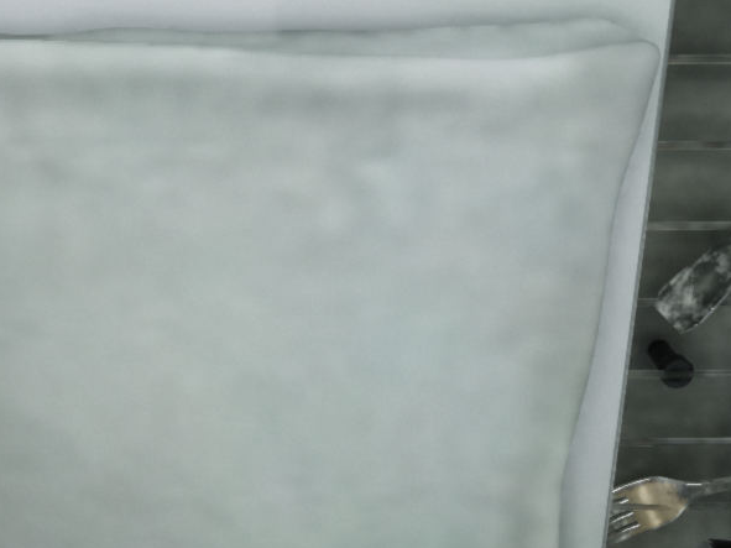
[request] Please compute the straight-line distance between the sink bottom grid at pixel (677, 365) and point (536, 155).
[reply] 289 millimetres
[request] Please compute the straight-line distance between point (350, 254) and point (113, 295).
[reply] 22 millimetres
[request] Please compute the straight-line distance between point (491, 290) and point (710, 100).
[reply] 289 millimetres
[request] Please compute the straight-line distance between point (417, 172) and point (437, 479).
[reply] 30 millimetres
